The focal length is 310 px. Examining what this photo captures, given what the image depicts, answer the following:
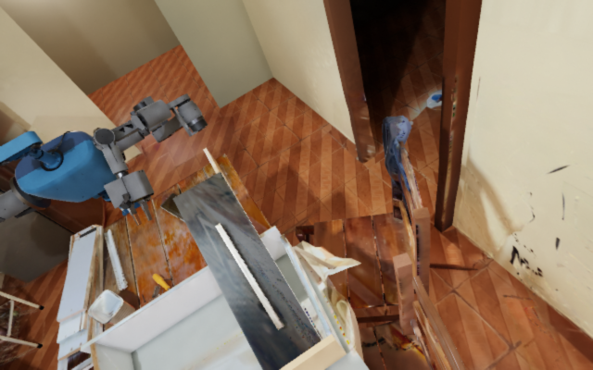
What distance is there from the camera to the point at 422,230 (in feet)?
2.431

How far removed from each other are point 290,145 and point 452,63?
170.9 centimetres

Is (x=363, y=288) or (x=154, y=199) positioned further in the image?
(x=154, y=199)

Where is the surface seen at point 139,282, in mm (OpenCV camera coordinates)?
(-578, 360, 1124)

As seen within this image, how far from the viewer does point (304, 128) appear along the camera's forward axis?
2691mm

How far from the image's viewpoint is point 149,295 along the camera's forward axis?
107.4 cm

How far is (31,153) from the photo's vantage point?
1.072 metres

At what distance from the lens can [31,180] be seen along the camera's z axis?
1.158 m

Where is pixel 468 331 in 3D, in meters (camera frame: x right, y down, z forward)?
(0.793, 0.678, 1.410)

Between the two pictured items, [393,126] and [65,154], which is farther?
[65,154]

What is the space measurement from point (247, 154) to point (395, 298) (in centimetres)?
187.7

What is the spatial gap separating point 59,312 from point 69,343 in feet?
0.393

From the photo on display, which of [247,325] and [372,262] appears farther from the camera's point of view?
[372,262]

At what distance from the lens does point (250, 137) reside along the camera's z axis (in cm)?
283.9

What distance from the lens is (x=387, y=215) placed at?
134.8 centimetres

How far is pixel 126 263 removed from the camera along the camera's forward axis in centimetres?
120.5

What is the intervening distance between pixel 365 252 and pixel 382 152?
45.73 inches

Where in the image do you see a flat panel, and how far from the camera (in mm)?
(249, 265), 852 mm
